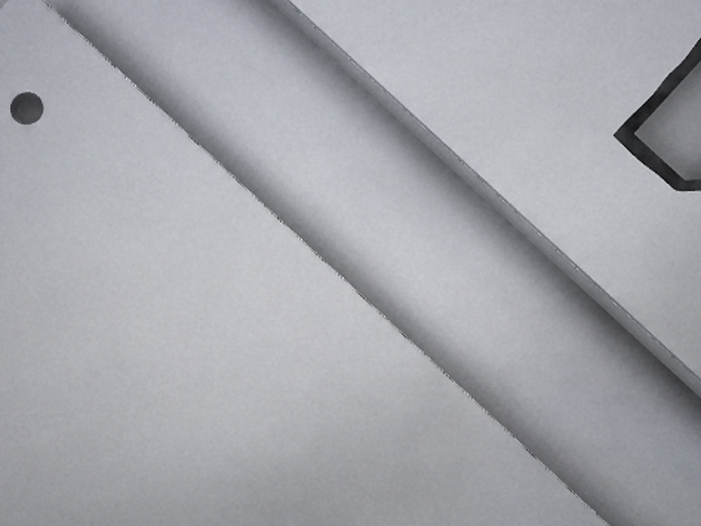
- What depth does the camera see the surface at x=359, y=388 at?
[A] 11.0 centimetres
[B] 37.4 centimetres
[C] 5.9 centimetres
[D] 20.2 centimetres
- [A] 11.0 centimetres
- the depth at the surface at x=609, y=357?
[A] 5.7 centimetres
[B] 2.8 centimetres
[C] 11.8 centimetres
[D] 24.3 centimetres
- [C] 11.8 centimetres
- At what distance from the camera does the surface at x=574, y=246 appear?
[A] 6.5 centimetres
[B] 11.0 centimetres
[C] 3.9 centimetres
[D] 18.6 centimetres
- [B] 11.0 centimetres
- Please report the distance between the lens and the surface at x=270, y=129.
[A] 12.0 centimetres
[B] 3.9 centimetres
[C] 6.9 centimetres
[D] 20.9 centimetres
- [A] 12.0 centimetres
- Estimate depth: the surface at x=314, y=483.
[A] 10.9 centimetres
[B] 2.3 centimetres
[C] 1.1 centimetres
[D] 5.0 centimetres
- [A] 10.9 centimetres
- Estimate depth: the surface at x=52, y=402.
[A] 2.0 centimetres
[B] 11.0 centimetres
[C] 3.5 centimetres
[D] 6.2 centimetres
- [B] 11.0 centimetres
- Say whether the surface at x=512, y=340 is located less than 30 centimetres from the camera that shot this.
[A] Yes
[B] No
- [A] Yes
